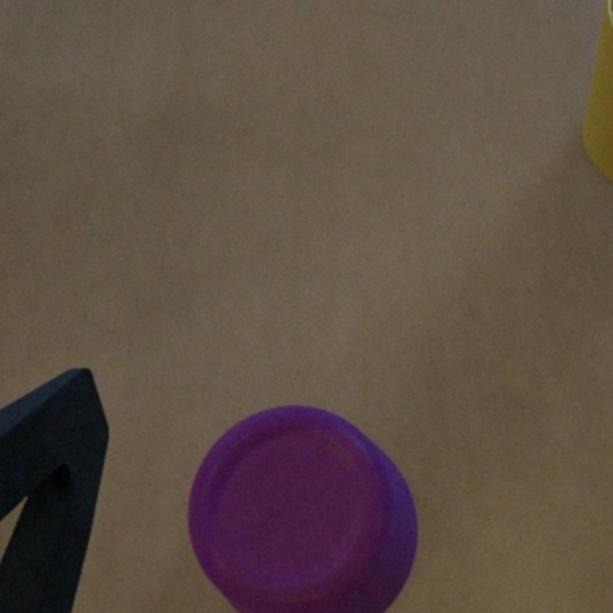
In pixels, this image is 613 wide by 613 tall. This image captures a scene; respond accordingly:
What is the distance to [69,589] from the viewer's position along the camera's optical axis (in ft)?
0.362

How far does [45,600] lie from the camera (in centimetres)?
10.4

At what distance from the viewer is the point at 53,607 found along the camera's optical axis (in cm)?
10.6

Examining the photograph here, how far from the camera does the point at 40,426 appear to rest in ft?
0.333

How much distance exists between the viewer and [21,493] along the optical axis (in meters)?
0.097

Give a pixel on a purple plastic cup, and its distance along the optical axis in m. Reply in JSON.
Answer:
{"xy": [296, 528], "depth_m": 0.204}

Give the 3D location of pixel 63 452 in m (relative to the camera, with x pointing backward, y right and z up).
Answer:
(-0.108, -0.033, -0.020)

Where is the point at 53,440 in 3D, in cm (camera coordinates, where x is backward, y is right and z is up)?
(-10.5, -3.3, -1.8)

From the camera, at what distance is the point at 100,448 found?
12.1 cm

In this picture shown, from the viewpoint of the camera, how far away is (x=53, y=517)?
10.9cm

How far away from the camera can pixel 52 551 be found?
10.6cm
